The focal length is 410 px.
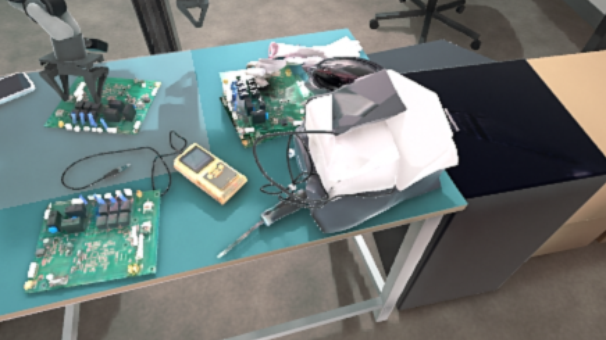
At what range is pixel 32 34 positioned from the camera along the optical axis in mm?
2307

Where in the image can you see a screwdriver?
(270, 215)

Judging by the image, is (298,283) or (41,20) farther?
(298,283)

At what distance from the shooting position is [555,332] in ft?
4.484

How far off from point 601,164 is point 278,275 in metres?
1.033

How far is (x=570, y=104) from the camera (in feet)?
3.806

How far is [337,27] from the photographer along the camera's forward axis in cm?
238.5

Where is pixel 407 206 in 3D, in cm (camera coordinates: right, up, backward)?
(20.5, -6.9, -79.2)

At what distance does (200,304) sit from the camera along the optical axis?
1.423 metres

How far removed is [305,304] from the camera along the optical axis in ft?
4.668

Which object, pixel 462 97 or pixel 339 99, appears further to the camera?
pixel 462 97

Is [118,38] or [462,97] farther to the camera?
[118,38]

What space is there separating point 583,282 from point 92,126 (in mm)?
1655

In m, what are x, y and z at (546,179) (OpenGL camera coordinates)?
(0.523, -0.020, -0.860)

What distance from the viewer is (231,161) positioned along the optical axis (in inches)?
33.61

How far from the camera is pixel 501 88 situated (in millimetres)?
1030

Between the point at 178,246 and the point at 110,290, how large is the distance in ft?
0.411

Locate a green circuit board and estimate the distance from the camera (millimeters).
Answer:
[81,254], 726 millimeters

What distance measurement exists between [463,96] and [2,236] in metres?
1.018
